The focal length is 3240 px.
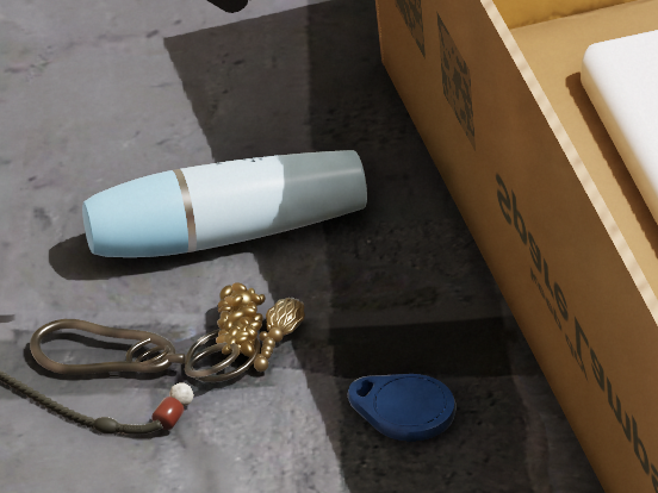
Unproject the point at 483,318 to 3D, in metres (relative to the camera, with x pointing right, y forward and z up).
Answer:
(0.047, 0.998, -0.022)

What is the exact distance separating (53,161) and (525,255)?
186mm

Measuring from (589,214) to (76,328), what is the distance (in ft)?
0.662

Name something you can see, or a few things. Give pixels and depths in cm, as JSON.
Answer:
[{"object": "metal keychain", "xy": [239, 310], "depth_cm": 99.2}, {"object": "cosmetic tube", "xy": [154, 216], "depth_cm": 100.9}, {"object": "blue key fob", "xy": [408, 417], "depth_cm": 95.9}]

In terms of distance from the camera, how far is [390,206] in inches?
40.96

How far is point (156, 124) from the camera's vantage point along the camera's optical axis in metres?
1.079

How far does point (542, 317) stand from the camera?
958 mm

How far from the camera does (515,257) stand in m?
0.974

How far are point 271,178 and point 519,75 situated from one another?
0.133 meters

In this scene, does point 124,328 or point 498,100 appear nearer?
point 498,100

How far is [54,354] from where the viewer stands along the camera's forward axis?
3.280 feet

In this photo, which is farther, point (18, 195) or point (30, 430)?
point (18, 195)

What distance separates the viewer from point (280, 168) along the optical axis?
1.020 m

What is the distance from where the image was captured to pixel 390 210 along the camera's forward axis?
103.9cm

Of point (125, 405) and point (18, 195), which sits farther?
point (18, 195)

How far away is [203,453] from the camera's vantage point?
3.149ft

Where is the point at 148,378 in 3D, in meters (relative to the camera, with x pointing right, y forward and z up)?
(-0.055, 0.987, -0.040)

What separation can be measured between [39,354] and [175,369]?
4.2 centimetres
